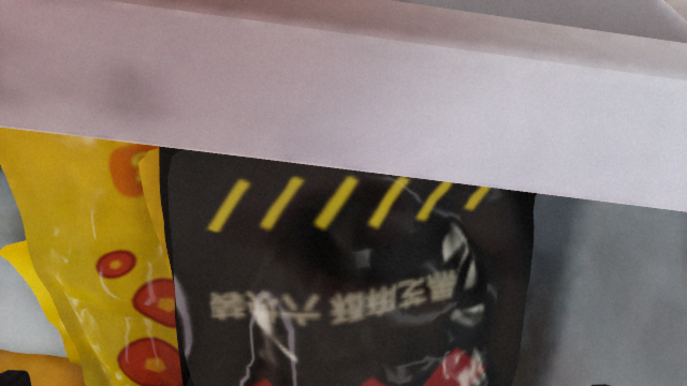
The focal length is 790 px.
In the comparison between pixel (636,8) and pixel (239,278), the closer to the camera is pixel (636,8).
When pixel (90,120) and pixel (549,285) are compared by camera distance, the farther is pixel (549,285).
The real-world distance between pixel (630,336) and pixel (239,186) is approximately 3.5 inches.
